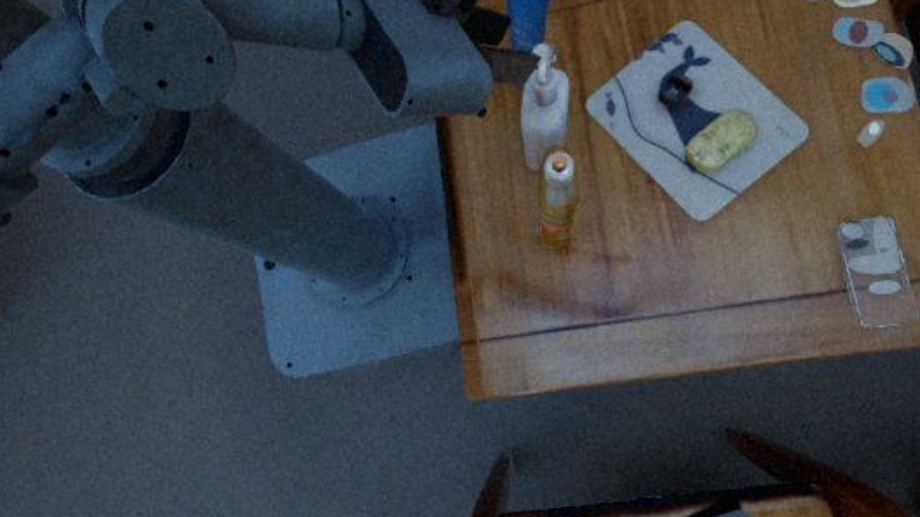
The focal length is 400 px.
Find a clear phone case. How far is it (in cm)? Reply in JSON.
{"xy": [868, 265], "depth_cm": 54.5}
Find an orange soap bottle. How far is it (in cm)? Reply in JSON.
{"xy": [556, 199], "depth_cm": 44.6}
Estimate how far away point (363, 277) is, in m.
0.831
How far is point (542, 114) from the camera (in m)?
0.510
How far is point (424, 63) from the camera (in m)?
0.276
